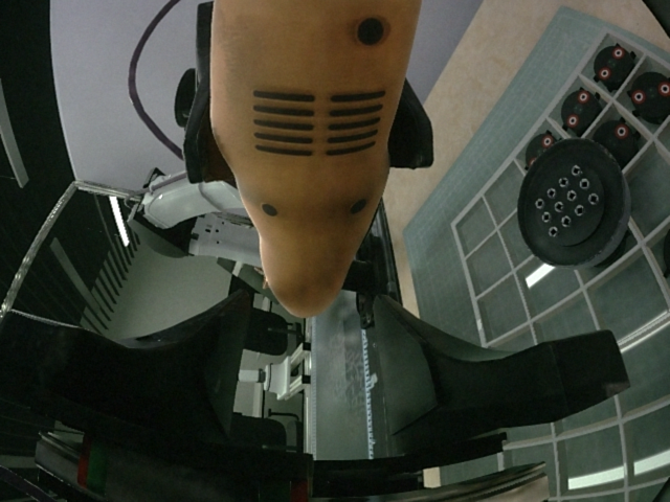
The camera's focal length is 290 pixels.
distance from camera to the round black dish located at (543,156) - 207 mm.
farther object (the power screwdriver located at (308,132) | the round black module located at (579,101)) - The round black module.
measured depth of point (496,76) - 319 mm.
closest to lens, point (229,200) or point (149,54) - Point (229,200).
point (518,124) camera depth - 277 mm.
nearer to lens (point (596,133) / point (428,261)) - Point (596,133).
camera depth of point (412,205) - 507 mm.
distance between the round black dish located at (543,156) and the power screwdriver located at (308,132) - 256 mm.
